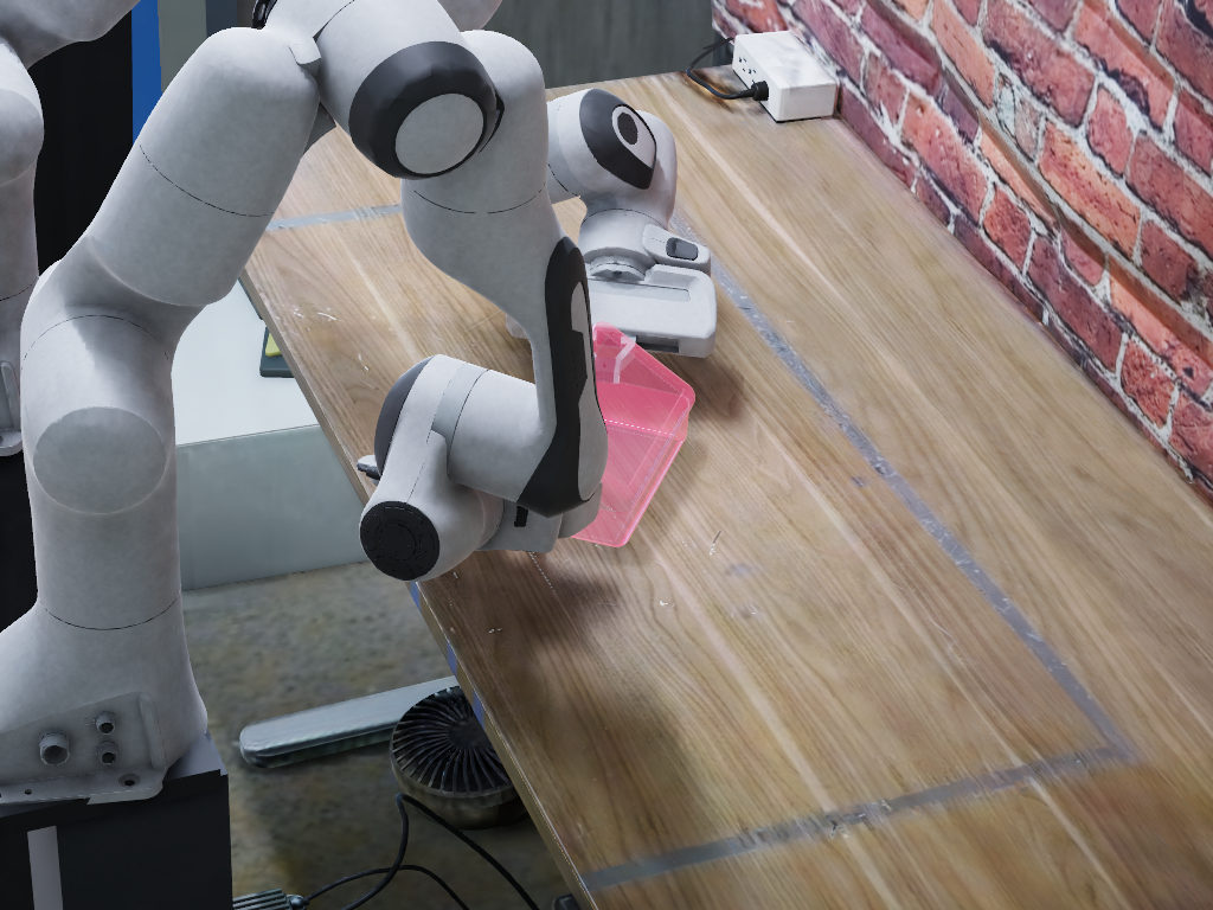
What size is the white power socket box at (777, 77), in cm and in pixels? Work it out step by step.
Real span ≈ 15.3 cm
Endpoints: (700, 84), (827, 73)
Apparent span = √((827 − 700)² + (84 − 73)²) = 127 px
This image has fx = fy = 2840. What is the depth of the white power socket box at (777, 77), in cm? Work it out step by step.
Distance = focal length × real span ÷ apparent span = 2840 × 15.3 ÷ 127 = 342.1 cm
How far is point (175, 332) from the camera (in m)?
2.111
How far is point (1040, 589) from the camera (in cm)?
252.2
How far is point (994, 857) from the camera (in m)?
2.228
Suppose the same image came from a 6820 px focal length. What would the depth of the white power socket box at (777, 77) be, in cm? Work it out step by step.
Distance = focal length × real span ÷ apparent span = 6820 × 15.3 ÷ 127 = 821.6 cm
